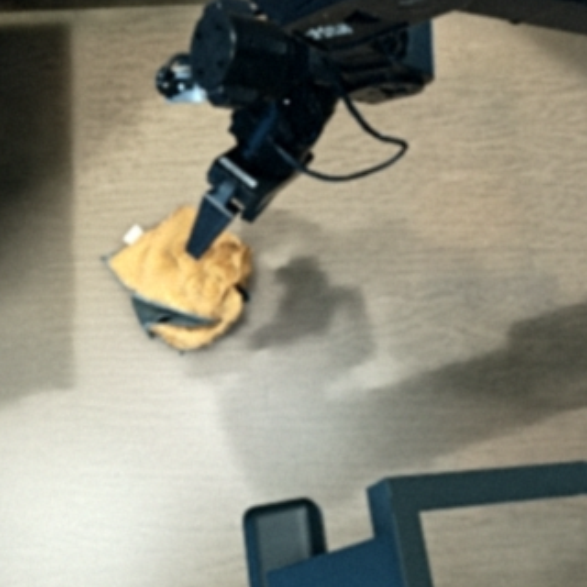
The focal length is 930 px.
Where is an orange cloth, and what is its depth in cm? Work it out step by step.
Pixel: (202, 283)
Edge pixels: (135, 314), (234, 235)
Size in pixels = sqrt((234 - 135)^2 + (314 - 235)^2) = 127 px
Actual size ≈ 12.7 cm
Depth = focal length * actual size / size in pixels = 930 * 12.7 / 127 = 93.0 cm
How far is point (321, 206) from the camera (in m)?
1.01
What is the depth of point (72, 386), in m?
0.91
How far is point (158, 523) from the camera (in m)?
0.87
